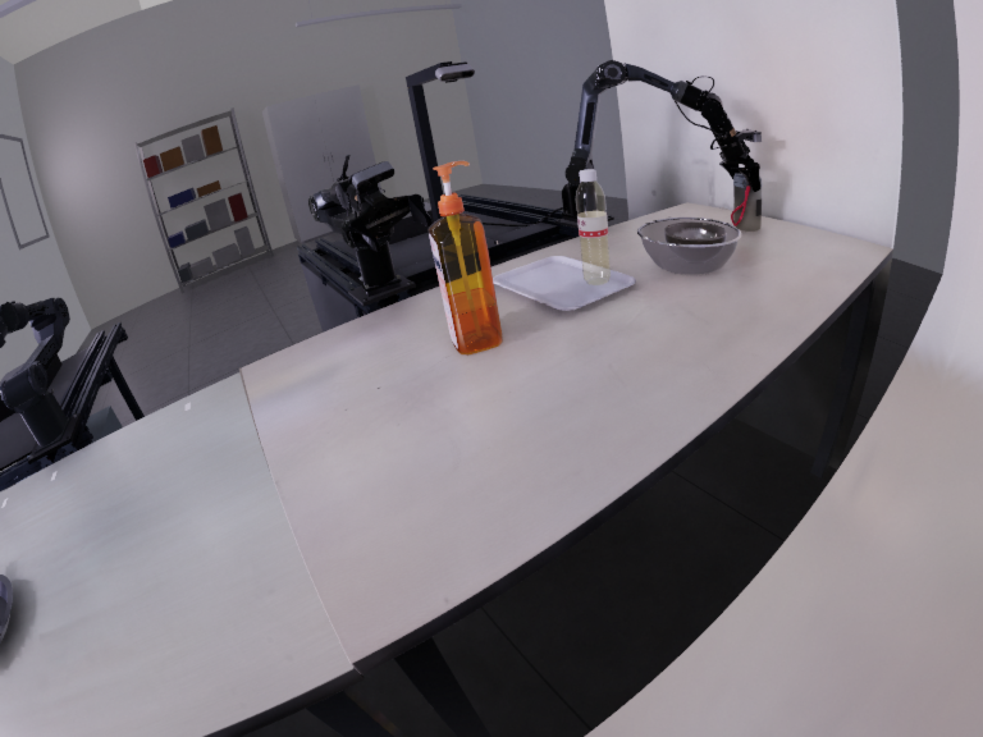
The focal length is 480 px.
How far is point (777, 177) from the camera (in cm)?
111.7
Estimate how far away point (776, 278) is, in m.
0.83
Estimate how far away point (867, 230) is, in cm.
95.2
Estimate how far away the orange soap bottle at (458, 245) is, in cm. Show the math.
True size ~ 28.7 cm
Opposite edges: (442, 165), (481, 351)
Apparent size = sqrt((481 - 442)**2 + (351 - 165)**2) = 190 px
Distance from the camera = focal length * true size / apparent size = 480 * 28.7 / 190 = 72.5 cm
